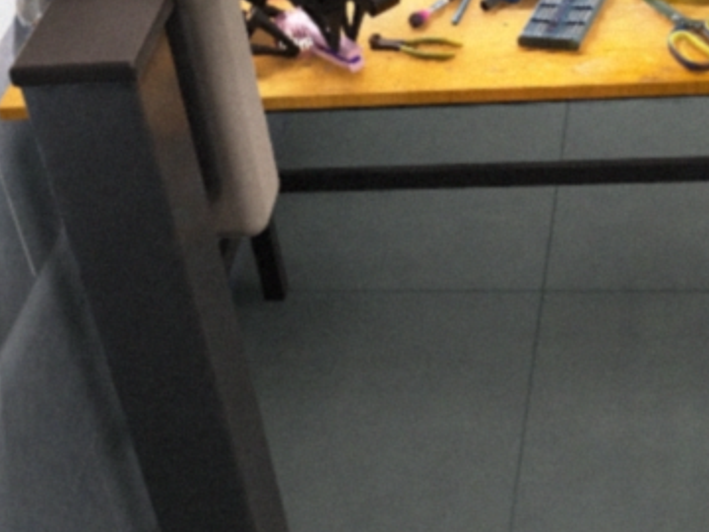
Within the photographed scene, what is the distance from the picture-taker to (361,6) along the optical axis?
1.755 m

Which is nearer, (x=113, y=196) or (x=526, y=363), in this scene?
(x=113, y=196)

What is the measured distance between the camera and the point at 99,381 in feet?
7.722

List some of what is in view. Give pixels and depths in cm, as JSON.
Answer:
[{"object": "green handled nippers", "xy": [398, 46], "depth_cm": 190.0}]

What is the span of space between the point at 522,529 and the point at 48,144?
133.2 centimetres

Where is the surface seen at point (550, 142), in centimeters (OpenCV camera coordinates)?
(39.9, -25.1, 326.3)

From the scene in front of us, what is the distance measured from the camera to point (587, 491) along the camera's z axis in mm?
2505

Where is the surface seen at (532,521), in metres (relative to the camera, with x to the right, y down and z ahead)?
(0.272, 0.389, 2.474)

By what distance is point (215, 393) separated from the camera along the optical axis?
1499mm

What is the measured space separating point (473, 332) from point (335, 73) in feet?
3.402

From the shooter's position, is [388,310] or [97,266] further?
[388,310]

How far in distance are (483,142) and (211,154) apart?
1.876 m

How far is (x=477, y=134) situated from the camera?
3325 millimetres

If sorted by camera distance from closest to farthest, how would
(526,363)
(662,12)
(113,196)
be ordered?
(113,196), (662,12), (526,363)

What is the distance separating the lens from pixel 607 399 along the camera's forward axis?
2.657 meters

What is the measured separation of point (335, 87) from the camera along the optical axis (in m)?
1.864

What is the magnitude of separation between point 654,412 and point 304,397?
59.4 cm

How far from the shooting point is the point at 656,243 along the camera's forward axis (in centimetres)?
295.7
